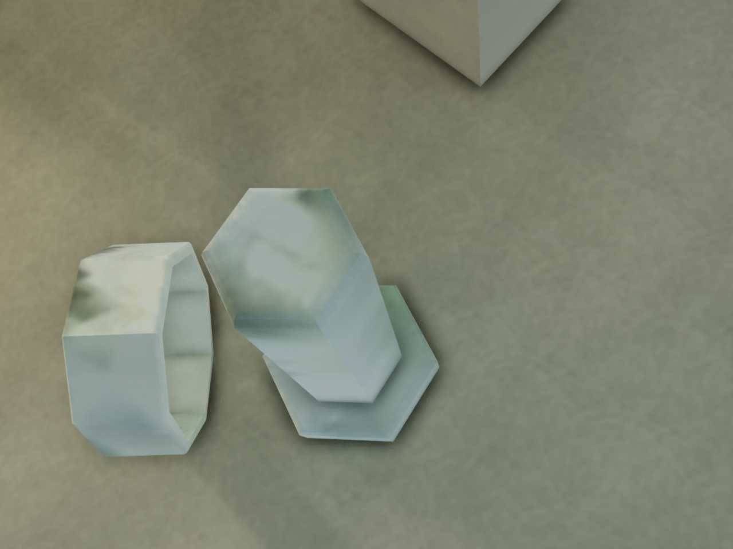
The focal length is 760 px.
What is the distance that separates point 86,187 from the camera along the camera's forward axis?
1.022ft

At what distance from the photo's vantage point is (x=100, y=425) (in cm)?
22.1

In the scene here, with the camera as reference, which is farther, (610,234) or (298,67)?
(298,67)

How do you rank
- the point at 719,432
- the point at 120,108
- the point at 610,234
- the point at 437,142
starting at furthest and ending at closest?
the point at 120,108
the point at 437,142
the point at 610,234
the point at 719,432

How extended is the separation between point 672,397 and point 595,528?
0.050 meters

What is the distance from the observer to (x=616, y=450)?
0.250 metres

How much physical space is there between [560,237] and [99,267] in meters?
0.157

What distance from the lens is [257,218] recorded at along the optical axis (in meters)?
0.158

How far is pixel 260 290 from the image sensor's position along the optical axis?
153mm

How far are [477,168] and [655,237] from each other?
6.9 cm

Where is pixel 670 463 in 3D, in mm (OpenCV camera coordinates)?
(99, 62, 246)

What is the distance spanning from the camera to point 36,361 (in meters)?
0.292

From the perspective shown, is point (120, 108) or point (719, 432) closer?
point (719, 432)

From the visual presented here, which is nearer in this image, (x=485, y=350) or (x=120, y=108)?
(x=485, y=350)

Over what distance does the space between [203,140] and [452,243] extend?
0.366ft

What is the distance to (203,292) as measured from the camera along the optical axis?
0.902 ft

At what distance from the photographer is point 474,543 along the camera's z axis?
9.78 inches

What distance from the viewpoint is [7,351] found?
0.970 feet

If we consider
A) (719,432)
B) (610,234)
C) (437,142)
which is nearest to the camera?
(719,432)

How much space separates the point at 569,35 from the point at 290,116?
11.5cm

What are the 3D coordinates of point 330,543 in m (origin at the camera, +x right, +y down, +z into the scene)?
(-0.012, 0.091, 0.256)

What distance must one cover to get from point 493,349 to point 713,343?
2.88 inches

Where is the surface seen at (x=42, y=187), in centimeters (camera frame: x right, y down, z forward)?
(-13.5, -3.6, 31.5)
